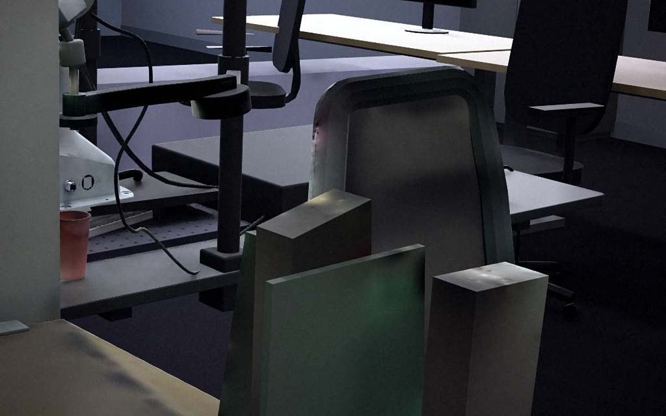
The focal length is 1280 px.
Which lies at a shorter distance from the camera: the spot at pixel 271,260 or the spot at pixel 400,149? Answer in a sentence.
Out of the spot at pixel 271,260 and the spot at pixel 400,149, closest to the camera is the spot at pixel 271,260.

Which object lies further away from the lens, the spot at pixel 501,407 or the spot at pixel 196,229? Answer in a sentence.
Comparing how far the spot at pixel 501,407 and the spot at pixel 196,229 are from the camera, the farther is the spot at pixel 196,229.

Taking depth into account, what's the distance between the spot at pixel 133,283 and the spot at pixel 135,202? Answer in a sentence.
The vector from the spot at pixel 133,283 to the spot at pixel 135,202 has a length of 22.6 centimeters.

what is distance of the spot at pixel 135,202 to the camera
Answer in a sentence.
The estimated depth of the spot at pixel 135,202 from the camera is 196.0 centimeters.

